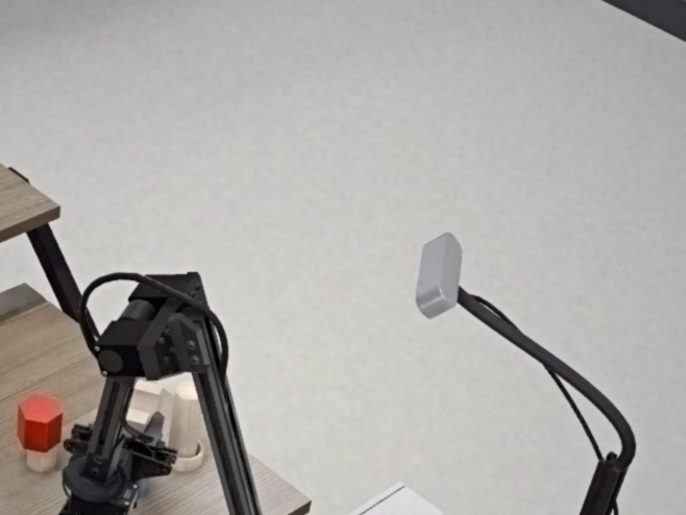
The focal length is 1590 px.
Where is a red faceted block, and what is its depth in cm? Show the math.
Position in the image: (30, 434)
Opposite edges: (38, 451), (41, 395)
Size in the image = √((41 − 38)² + (451 − 395)²) = 56 px
True size ≈ 5.4 cm
Depth = focal length × true size / size in the image = 1590 × 5.4 / 56 = 153.3 cm
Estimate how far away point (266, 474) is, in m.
1.606
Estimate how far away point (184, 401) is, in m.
1.542
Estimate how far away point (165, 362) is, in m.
1.172
